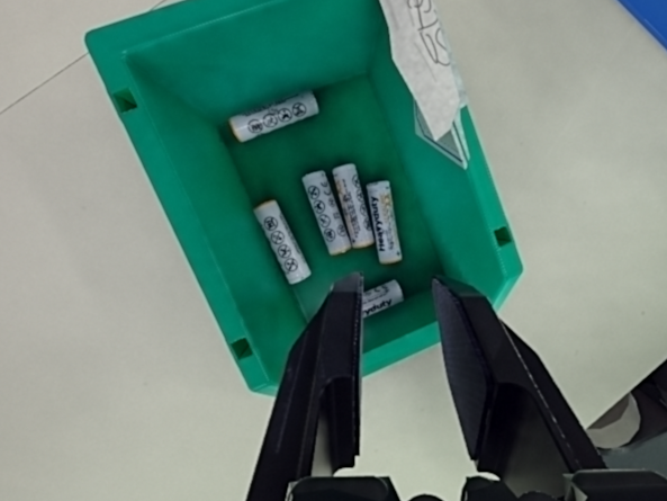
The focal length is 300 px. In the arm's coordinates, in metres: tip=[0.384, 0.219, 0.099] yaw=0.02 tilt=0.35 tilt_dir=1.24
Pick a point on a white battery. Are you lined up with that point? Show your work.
White battery: pixel (313, 182)
Going straight down, the gripper lands at: (368, 253)
Gap right in the image ≈ -0.032 m
Gap up in the image ≈ 0.044 m
Image right, in the arm's axes = (cos(yaw), sin(yaw)) = (cos(0.02), sin(0.02)) = (1.000, 0.020)
Image up, in the arm's axes = (-sin(yaw), cos(yaw)) = (-0.020, 1.000)
Move = gap right × image right + gap up × image up = -0.032 × (1.000, 0.020) + 0.044 × (-0.020, 1.000) = (-0.033, 0.043) m
New position = tip + move = (0.384, 0.219) + (-0.033, 0.043) = (0.351, 0.262) m
Length of the move = √((-0.033)² + 0.043²) = 0.054 m
Lined up (within 0.02 m)? 0.054 ≥ 0.02, so no
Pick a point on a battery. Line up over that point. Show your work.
Battery: pixel (376, 296)
Going straight down, the gripper lands at: (368, 253)
Gap right in the image ≈ 0.002 m
Gap up in the image ≈ -0.025 m
Image right, in the arm's axes = (cos(yaw), sin(yaw)) = (cos(0.02), sin(0.02)) = (1.000, 0.020)
Image up, in the arm's axes = (-sin(yaw), cos(yaw)) = (-0.020, 1.000)
Move = gap right × image right + gap up × image up = 0.002 × (1.000, 0.020) + (-0.025) × (-0.020, 1.000) = (0.003, -0.025) m
New position = tip + move = (0.384, 0.219) + (0.003, -0.025) = (0.387, 0.194) m
Length of the move = √(0.003² + (-0.025)²) = 0.025 m
Lined up before the move (within 0.02 m)? 0.025 ≥ 0.02, so no
